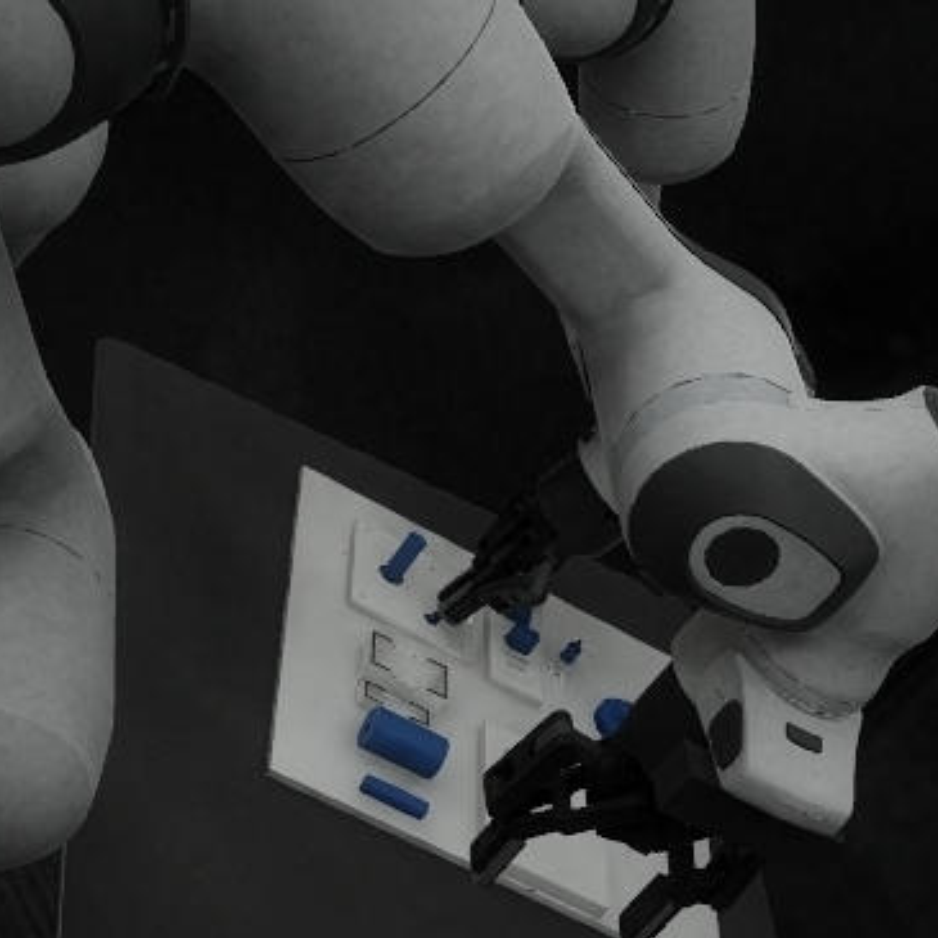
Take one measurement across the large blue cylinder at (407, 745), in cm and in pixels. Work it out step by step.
True size: about 6.4 cm
Opposite edges: (362, 722), (442, 763)
Size in the image = sqrt((442 - 362)^2 + (763 - 722)^2) = 90 px
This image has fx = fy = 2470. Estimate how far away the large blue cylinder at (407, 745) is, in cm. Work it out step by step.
Distance = focal length * true size / size in the image = 2470 * 6.4 / 90 = 175.6 cm
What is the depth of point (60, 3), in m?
0.801
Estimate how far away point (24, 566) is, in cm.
104.0
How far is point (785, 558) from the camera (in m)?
1.059
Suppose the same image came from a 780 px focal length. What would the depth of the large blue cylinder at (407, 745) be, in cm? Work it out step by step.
Distance = focal length * true size / size in the image = 780 * 6.4 / 90 = 55.5 cm
